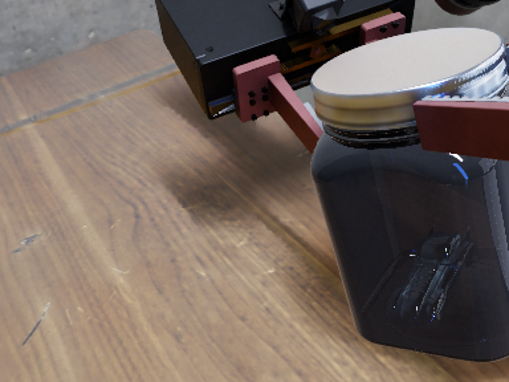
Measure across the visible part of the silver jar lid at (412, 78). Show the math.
True span ≈ 7.8 cm
Endpoints: (314, 98), (507, 60)
Span in pixels = sqrt((507 - 314)^2 + (98 - 60)^2) = 197 px
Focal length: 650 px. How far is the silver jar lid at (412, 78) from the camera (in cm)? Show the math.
Depth = focal length * true span / span in pixels = 650 * 7.8 / 197 = 25.7 cm
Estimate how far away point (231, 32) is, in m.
0.379
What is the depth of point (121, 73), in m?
0.805
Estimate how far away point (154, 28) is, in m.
0.982
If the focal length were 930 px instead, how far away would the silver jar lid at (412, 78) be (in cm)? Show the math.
Depth = focal length * true span / span in pixels = 930 * 7.8 / 197 = 36.8 cm
